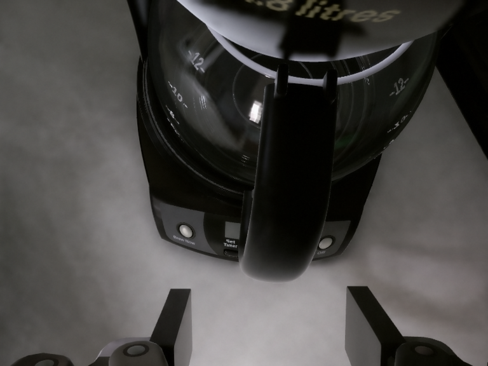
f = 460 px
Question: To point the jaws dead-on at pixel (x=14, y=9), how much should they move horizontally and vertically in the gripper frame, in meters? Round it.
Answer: 0.19 m left, then 0.15 m up.

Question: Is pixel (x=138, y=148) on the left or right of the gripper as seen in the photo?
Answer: Left.

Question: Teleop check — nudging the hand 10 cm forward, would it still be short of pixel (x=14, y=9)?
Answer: Yes.

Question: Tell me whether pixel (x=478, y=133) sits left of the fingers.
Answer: No.

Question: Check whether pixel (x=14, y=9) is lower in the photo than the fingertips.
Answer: No.

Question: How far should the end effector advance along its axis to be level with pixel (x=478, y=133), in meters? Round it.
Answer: 0.24 m.

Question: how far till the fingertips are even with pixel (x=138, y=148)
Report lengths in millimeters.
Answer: 211 mm.

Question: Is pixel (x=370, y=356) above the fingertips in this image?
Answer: No.

